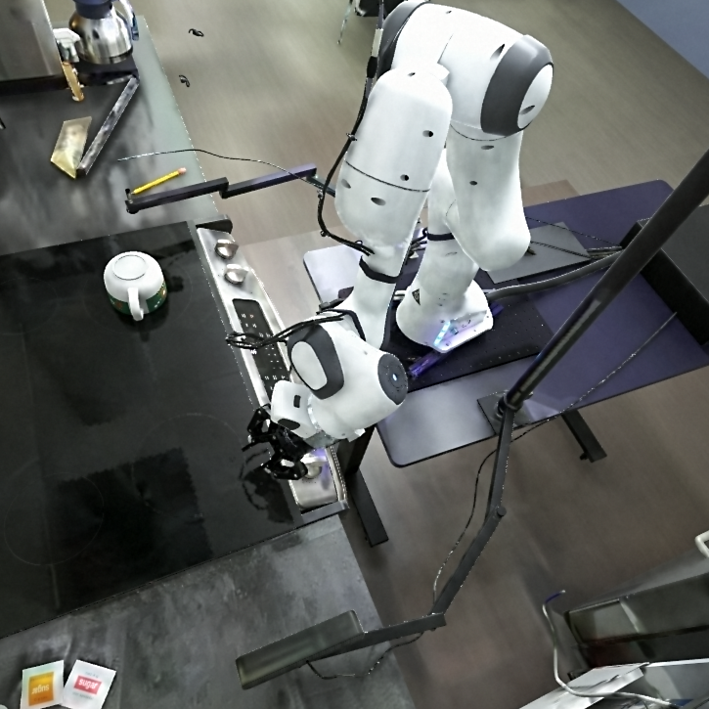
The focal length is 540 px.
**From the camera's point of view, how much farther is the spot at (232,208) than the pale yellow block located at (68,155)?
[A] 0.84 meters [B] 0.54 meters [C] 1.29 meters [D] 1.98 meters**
C

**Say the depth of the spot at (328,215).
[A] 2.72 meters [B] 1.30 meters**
A

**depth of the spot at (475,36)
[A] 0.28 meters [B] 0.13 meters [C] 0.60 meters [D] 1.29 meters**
C

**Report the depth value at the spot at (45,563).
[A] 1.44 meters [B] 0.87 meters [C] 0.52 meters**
B

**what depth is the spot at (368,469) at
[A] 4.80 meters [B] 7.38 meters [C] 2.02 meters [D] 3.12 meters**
C

